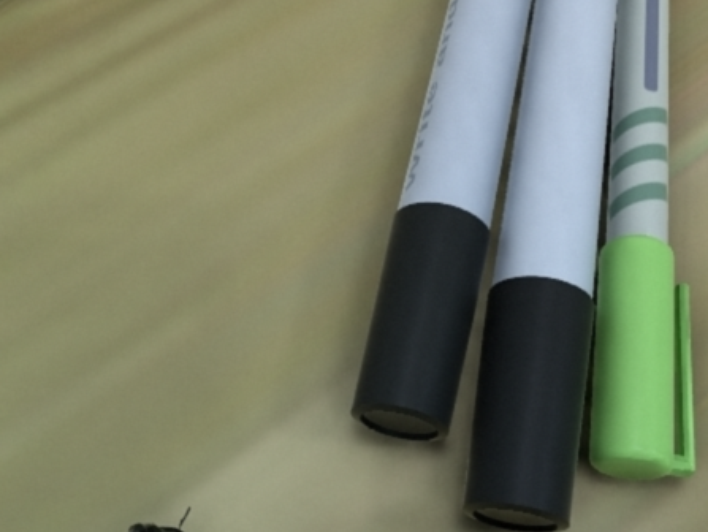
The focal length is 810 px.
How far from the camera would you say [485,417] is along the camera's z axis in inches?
4.65

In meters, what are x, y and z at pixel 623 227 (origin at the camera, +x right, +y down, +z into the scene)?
(0.046, -0.007, 0.136)

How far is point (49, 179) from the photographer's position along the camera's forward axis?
0.166 m

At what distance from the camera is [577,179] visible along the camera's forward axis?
0.134 m

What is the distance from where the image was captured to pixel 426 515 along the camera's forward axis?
0.126 metres

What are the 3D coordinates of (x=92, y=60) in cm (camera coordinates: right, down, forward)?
(-5.7, -4.5, 18.2)

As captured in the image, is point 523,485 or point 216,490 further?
point 216,490

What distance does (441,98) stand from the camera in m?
0.147

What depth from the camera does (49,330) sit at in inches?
5.87

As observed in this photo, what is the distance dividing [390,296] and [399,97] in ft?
0.188

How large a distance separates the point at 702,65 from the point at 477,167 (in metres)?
0.063

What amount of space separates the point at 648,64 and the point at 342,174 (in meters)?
0.063

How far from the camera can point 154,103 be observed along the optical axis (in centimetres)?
17.4

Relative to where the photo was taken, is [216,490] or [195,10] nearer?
[216,490]

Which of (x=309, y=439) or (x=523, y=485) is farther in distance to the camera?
(x=309, y=439)

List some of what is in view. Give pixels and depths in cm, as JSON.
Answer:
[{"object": "black white marker", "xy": [566, 155], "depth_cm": 13.6}]

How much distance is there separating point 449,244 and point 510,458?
0.036m

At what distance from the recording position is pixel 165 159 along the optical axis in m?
0.166
